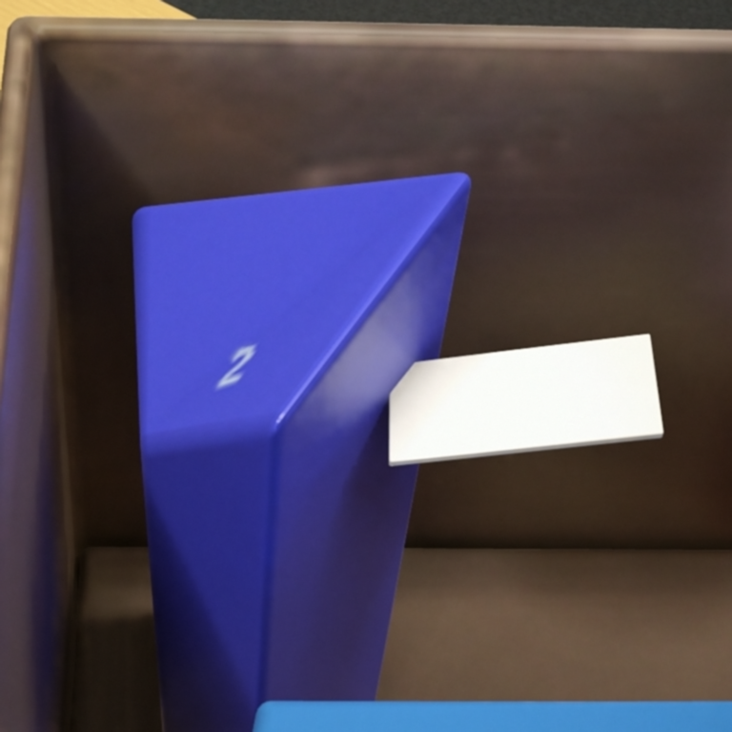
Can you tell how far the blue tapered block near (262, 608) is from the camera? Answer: About 454 mm
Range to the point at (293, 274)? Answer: About 460 mm
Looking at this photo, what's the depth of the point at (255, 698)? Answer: About 481 mm
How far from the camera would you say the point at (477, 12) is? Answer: About 2089 mm
